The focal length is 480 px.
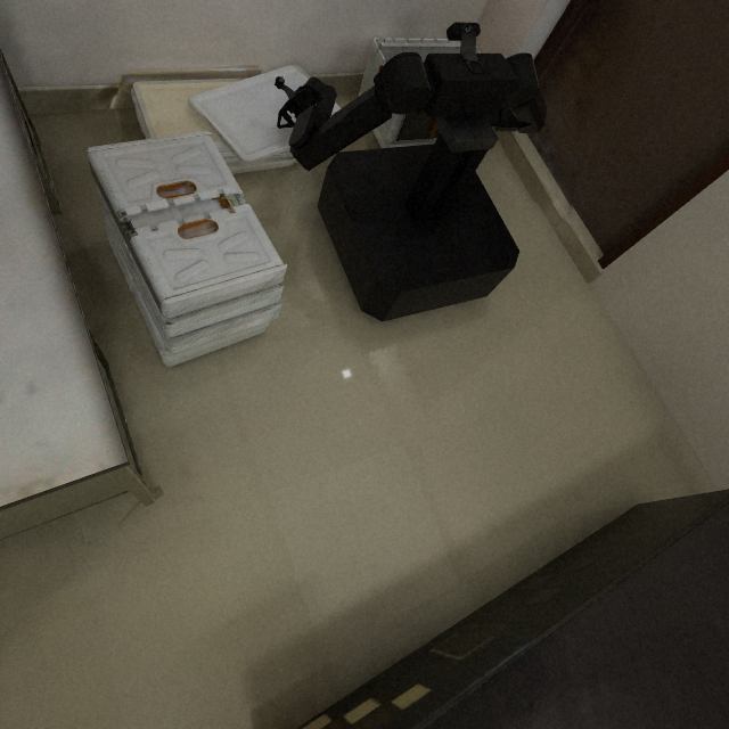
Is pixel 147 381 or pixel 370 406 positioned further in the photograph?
pixel 370 406

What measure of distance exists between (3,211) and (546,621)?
1412 mm

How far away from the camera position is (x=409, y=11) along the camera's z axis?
78.63 inches

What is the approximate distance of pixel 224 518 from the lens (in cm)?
139.3

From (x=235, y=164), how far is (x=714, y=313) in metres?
1.882

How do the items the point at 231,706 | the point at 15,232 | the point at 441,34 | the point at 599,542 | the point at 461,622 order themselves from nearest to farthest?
the point at 15,232 < the point at 231,706 < the point at 461,622 < the point at 599,542 < the point at 441,34

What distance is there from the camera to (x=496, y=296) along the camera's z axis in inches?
78.87

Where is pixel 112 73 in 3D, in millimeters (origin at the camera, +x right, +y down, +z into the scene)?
(-924, -1065, 1741)

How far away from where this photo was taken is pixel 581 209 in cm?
219.0

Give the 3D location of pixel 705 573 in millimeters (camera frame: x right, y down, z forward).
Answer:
(916, 561, 1277)

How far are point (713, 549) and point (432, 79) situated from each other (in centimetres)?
151.9

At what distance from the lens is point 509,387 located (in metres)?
1.841

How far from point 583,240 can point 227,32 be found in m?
1.694

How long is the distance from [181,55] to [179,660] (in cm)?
201.2

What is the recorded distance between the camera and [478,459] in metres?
1.687

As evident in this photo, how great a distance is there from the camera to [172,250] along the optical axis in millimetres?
1230

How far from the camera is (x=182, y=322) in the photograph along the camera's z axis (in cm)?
126.1

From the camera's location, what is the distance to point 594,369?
199.1 centimetres

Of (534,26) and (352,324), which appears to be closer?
(352,324)

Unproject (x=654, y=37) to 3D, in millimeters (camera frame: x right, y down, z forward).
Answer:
(1053, -1189, 1727)

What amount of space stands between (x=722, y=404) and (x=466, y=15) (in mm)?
1965

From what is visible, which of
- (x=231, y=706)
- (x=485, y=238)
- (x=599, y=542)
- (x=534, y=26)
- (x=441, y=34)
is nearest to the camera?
(x=231, y=706)

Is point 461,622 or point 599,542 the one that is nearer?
point 461,622
